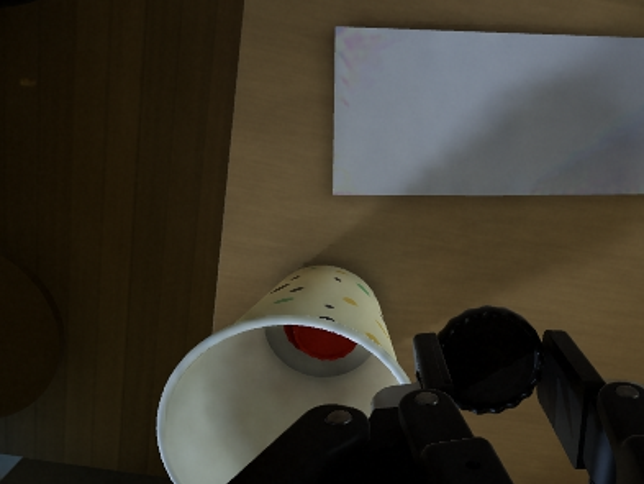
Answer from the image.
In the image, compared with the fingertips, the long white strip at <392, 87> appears higher.
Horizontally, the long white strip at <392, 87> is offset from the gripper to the left.
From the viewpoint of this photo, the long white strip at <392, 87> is 27.5 cm away.
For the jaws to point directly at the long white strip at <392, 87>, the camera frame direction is up.
